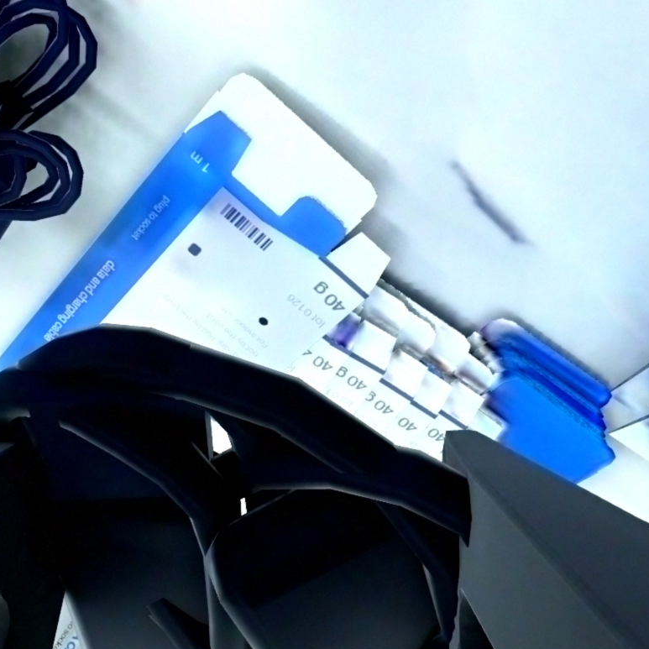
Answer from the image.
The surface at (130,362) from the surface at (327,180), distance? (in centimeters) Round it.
~25 cm
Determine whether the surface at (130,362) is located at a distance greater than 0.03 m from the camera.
yes
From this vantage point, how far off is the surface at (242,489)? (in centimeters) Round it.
~7 cm
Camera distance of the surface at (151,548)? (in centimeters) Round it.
~8 cm
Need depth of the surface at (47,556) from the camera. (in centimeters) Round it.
~8 cm
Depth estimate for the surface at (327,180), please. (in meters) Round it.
~0.32 m
